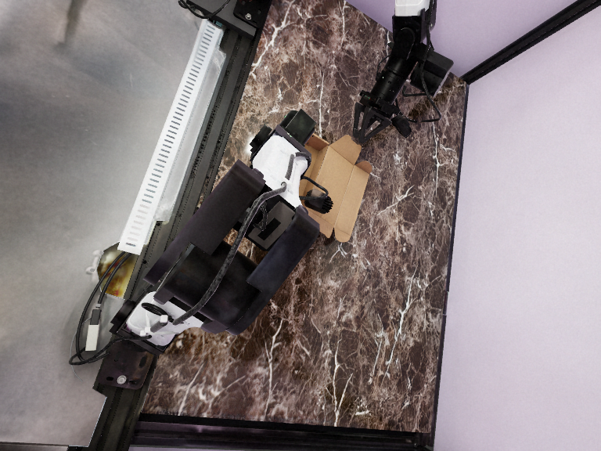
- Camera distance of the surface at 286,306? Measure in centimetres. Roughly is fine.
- 70 cm
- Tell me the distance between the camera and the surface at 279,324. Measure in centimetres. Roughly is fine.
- 69 cm
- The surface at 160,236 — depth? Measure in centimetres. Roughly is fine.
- 61 cm
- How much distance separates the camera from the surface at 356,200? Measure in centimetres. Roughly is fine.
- 78 cm
